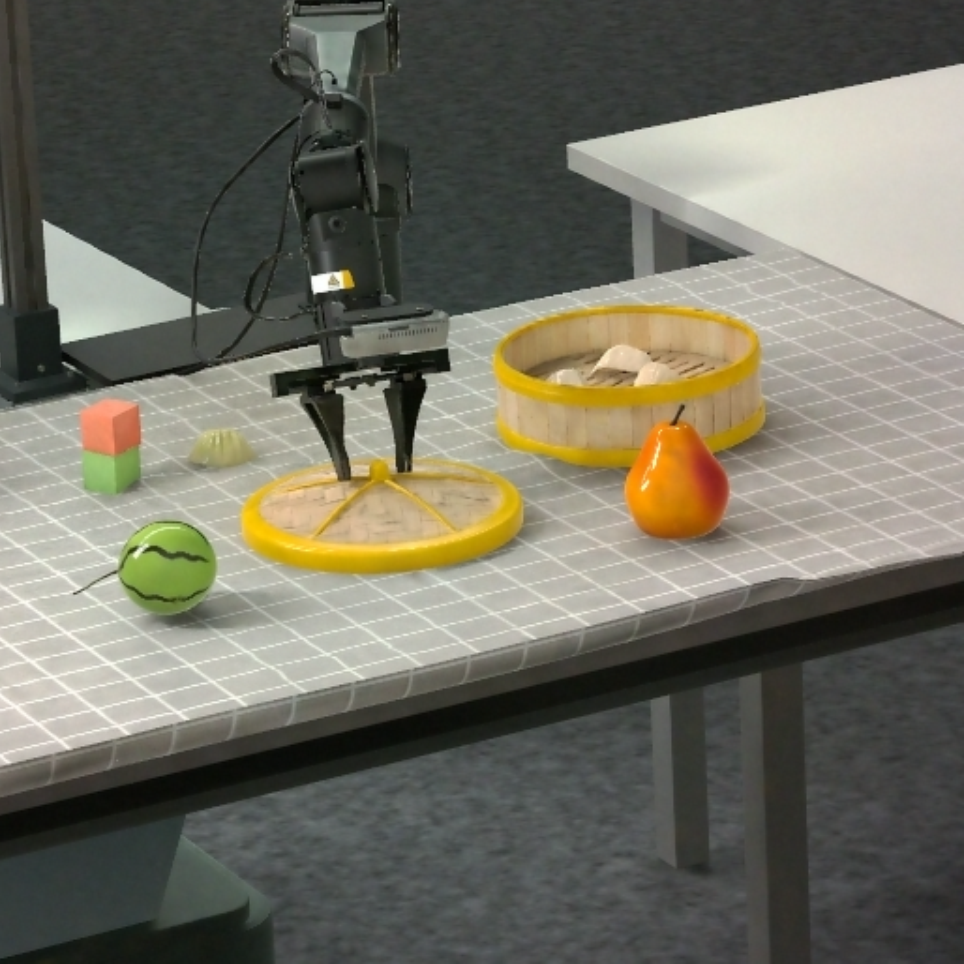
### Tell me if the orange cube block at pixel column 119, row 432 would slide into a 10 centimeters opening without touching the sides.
Yes.

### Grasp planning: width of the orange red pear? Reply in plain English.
Looks like 8 centimeters.

